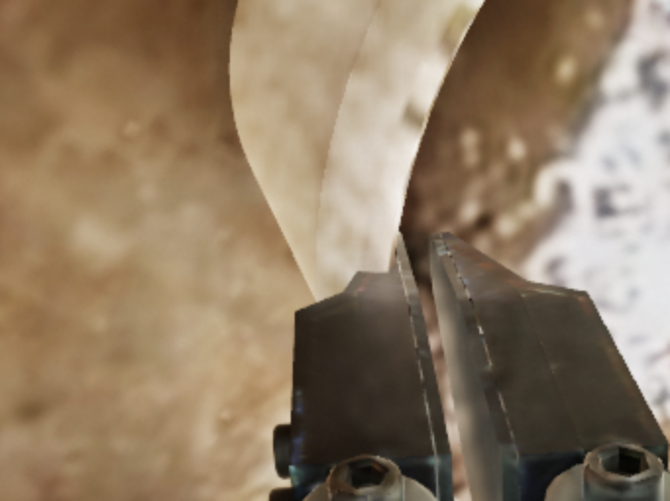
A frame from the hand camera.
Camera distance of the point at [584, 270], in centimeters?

14.7 centimeters.

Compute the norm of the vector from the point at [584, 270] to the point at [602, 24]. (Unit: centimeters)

3.4 centimeters.

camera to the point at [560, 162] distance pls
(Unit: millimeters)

140 millimeters.

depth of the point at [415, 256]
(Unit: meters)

0.138 meters.

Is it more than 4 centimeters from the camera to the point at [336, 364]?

Yep.

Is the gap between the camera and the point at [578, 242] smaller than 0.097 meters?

Nope.

